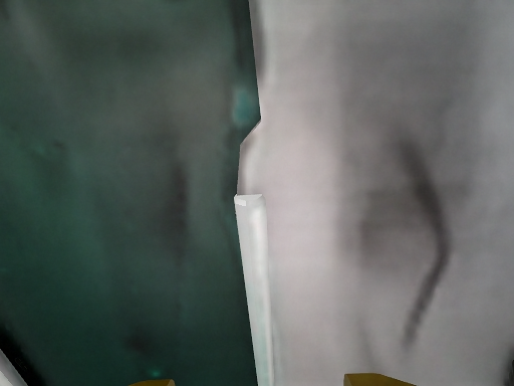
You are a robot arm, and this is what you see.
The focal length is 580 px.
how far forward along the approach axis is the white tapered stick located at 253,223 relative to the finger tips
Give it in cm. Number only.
2.0
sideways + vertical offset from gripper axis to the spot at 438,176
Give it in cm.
3.2 to the right and 3.0 up
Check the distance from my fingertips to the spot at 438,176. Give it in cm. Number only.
4.9
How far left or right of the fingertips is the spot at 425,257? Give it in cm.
3.2 to the right
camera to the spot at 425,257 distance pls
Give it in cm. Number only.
10.9
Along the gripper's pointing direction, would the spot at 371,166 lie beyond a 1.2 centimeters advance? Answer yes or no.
Yes.
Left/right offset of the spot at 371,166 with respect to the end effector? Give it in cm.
2.0 to the right
